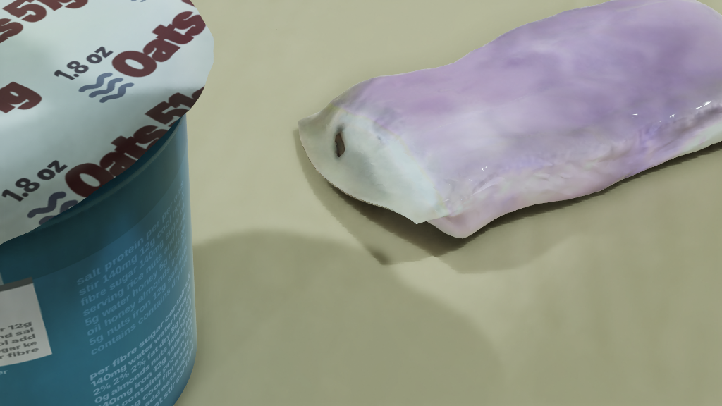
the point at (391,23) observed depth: 41.4 cm
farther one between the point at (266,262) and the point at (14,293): The point at (266,262)
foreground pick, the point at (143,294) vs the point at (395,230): The point at (143,294)
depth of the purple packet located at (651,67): 36.0 cm
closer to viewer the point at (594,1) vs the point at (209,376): The point at (209,376)
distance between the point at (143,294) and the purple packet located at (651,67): 15.9 cm
